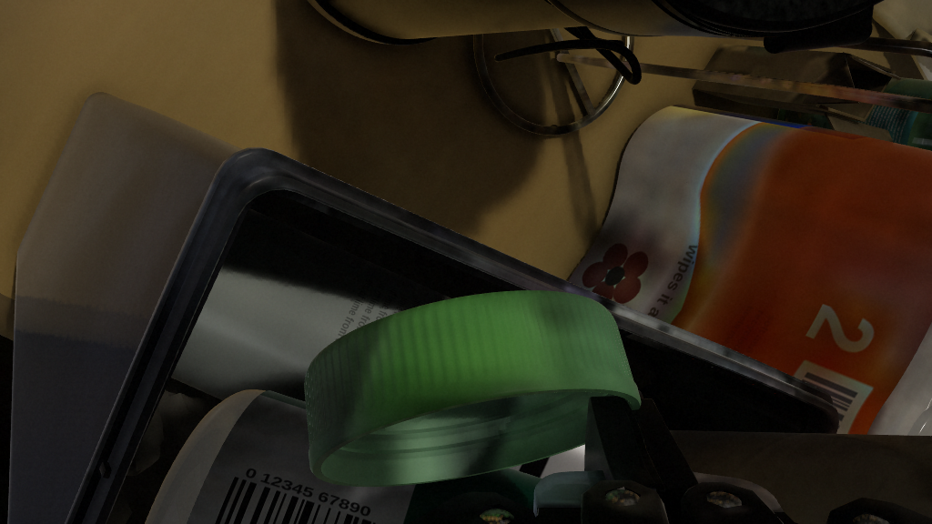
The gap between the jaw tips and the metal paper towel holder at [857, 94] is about 31 centimeters.
